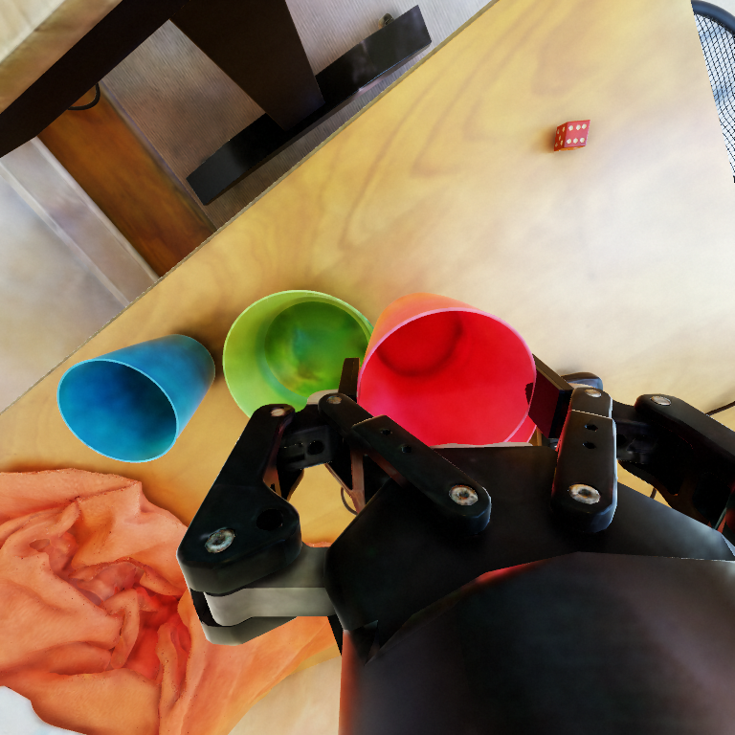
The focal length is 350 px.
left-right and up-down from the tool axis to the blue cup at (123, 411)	8.6 inches left; 2.7 inches down
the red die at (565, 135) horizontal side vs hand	Right
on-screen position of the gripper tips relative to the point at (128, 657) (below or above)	Above
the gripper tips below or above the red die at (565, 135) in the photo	Below
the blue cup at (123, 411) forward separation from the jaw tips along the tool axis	2.8 inches
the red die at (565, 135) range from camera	8.6 inches
